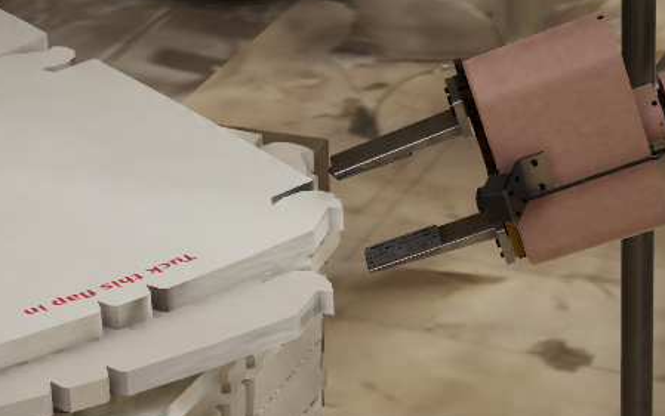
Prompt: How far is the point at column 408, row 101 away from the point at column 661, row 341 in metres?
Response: roughly 0.60 m

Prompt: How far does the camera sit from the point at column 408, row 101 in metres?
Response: roughly 2.84 m

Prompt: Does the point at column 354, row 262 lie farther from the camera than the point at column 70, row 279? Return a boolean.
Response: true

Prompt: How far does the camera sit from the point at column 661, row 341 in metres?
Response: roughly 2.35 m

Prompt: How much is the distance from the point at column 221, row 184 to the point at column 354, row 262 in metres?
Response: roughly 0.90 m

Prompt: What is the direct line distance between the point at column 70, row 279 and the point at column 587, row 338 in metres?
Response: roughly 0.95 m

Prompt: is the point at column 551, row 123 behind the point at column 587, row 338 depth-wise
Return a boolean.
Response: false

